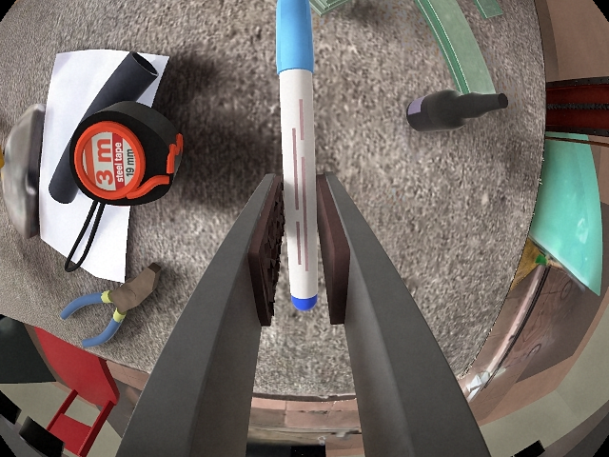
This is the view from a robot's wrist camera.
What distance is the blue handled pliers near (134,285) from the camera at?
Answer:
0.189 m
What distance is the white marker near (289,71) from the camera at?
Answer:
0.072 m
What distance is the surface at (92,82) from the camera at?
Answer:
0.139 m
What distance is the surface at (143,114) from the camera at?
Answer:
0.122 m
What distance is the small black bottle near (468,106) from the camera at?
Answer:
0.096 m
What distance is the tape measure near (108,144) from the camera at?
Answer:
0.112 m
